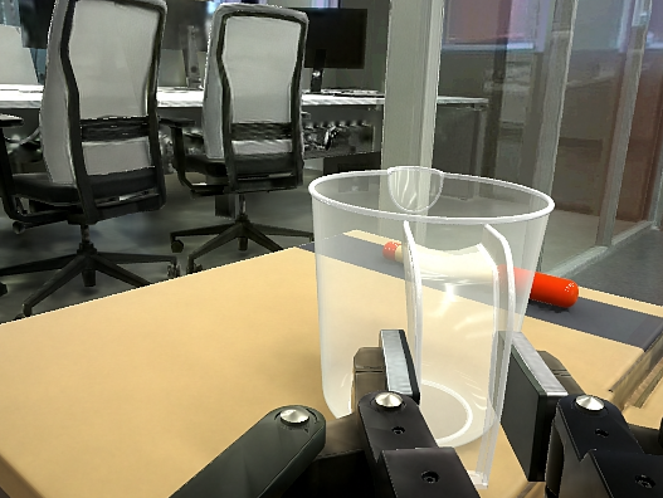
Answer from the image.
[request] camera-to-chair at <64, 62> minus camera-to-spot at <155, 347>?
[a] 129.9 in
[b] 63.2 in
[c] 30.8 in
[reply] b
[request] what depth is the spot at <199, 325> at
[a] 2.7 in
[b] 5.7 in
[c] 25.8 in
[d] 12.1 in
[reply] d
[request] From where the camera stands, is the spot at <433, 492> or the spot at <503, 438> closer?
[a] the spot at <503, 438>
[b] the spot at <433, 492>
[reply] b
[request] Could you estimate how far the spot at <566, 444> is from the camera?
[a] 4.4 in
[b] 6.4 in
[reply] a
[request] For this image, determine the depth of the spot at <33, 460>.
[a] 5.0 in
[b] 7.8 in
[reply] b
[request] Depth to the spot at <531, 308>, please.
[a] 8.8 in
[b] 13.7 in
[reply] b
